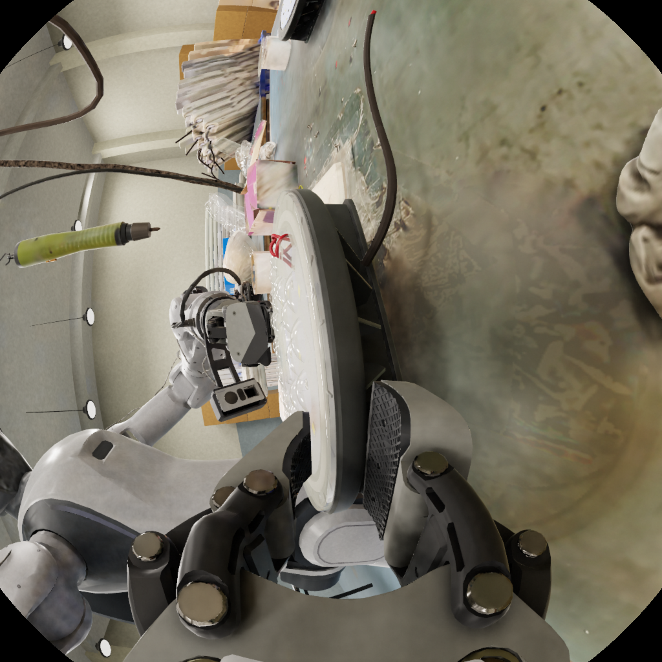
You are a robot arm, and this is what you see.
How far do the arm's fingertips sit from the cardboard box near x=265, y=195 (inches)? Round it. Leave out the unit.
15
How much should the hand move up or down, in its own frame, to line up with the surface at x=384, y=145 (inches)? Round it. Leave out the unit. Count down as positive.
-5
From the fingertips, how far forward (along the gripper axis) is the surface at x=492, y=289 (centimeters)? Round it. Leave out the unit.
3
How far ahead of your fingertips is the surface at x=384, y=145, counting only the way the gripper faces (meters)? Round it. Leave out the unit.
0.05
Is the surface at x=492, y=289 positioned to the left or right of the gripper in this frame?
right
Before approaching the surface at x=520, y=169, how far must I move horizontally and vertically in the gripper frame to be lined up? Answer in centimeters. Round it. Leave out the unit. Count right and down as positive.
[8, -11]
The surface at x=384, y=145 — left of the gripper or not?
no
